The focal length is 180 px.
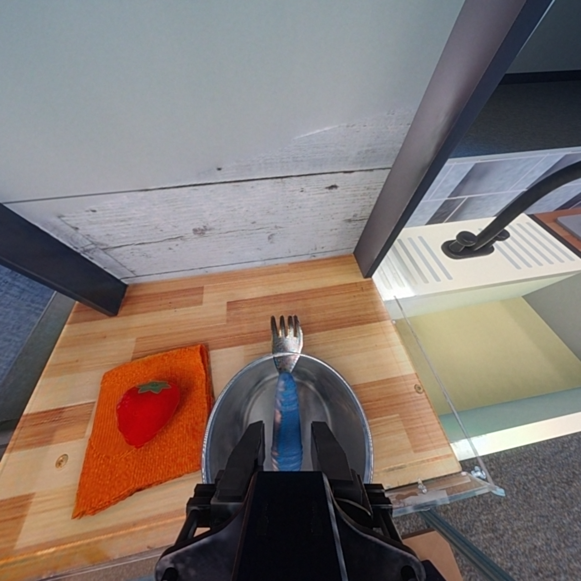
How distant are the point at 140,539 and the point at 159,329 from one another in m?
0.164

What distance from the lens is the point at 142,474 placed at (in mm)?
140

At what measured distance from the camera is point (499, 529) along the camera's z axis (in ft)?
1.551

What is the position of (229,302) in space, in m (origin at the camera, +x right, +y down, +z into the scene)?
(-0.078, 0.016, 0.225)

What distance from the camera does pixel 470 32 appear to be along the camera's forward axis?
93 mm

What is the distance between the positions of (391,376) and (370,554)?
0.460ft

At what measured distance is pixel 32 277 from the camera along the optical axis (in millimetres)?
150

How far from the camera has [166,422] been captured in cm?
14.5

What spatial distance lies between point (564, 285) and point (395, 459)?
39.7cm

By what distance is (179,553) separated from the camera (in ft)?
0.214

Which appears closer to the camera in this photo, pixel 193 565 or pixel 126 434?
pixel 193 565

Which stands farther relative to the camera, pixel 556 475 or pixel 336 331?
pixel 556 475

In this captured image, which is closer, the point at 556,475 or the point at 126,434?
the point at 126,434

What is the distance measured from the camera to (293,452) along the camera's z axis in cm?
13.1

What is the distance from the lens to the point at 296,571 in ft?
0.140

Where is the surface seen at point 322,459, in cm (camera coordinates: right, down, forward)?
(1.7, 9.2, 9.6)

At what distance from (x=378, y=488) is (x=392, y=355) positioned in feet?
0.417
